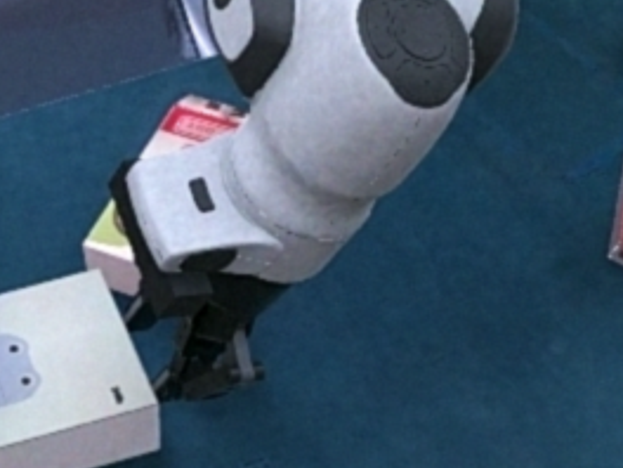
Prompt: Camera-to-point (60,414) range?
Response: 107.6 centimetres.

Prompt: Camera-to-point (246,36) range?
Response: 94.4 centimetres.

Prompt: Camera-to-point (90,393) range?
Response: 108.9 centimetres.

